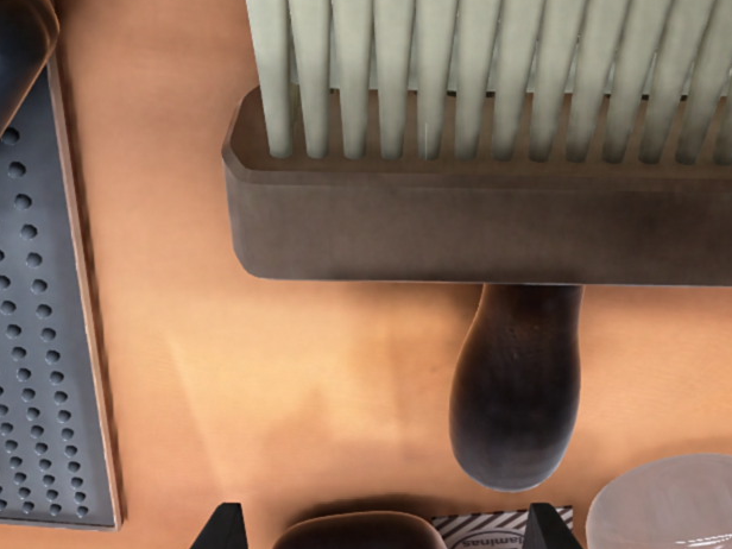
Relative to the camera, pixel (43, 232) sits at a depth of 16.9 centimeters.
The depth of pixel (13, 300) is 18.2 centimeters.
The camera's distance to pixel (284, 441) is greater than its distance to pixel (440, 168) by 10.5 centimeters.
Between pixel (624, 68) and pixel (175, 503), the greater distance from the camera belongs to pixel (175, 503).
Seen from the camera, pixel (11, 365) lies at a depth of 19.8 centimeters.
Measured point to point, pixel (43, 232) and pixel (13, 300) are 2.4 centimeters apart.
